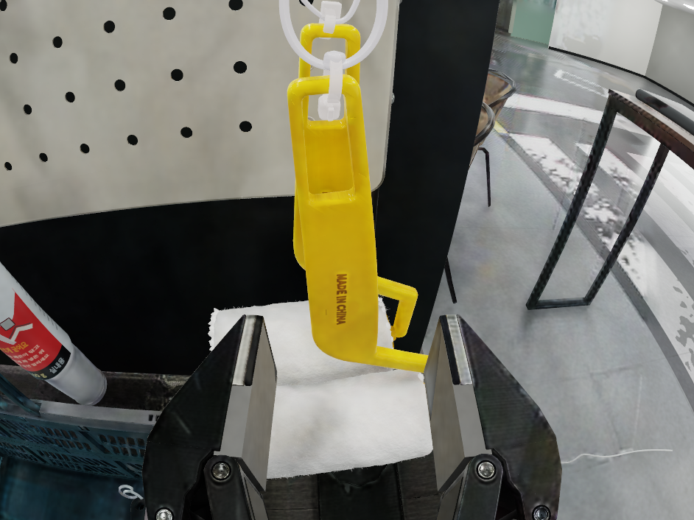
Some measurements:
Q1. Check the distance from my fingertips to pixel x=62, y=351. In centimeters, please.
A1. 18.6 centimetres

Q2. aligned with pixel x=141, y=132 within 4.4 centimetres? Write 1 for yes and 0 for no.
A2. 0

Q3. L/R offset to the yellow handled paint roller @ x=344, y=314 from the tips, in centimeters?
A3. left: 0.2 centimetres

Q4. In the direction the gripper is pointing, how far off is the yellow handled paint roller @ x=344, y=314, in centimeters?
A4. 1.4 centimetres

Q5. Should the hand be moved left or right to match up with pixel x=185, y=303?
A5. left

